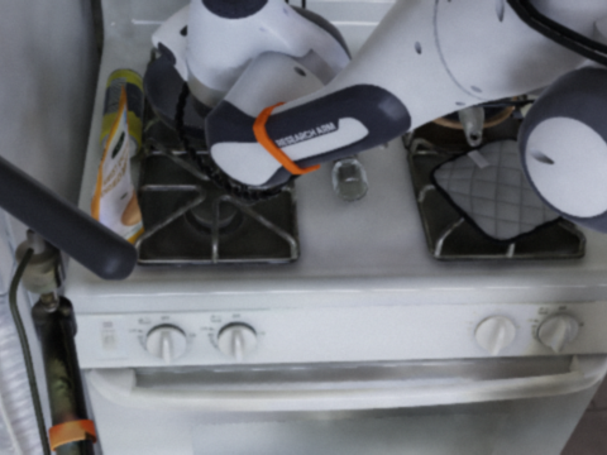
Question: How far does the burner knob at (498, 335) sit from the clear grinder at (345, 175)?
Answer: ~296 millimetres

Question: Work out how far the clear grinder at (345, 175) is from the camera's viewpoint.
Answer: ~1162 millimetres

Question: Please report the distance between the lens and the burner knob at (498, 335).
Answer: ~1102 millimetres

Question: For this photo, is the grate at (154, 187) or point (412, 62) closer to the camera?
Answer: point (412, 62)

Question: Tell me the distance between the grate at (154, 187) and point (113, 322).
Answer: ~189 millimetres

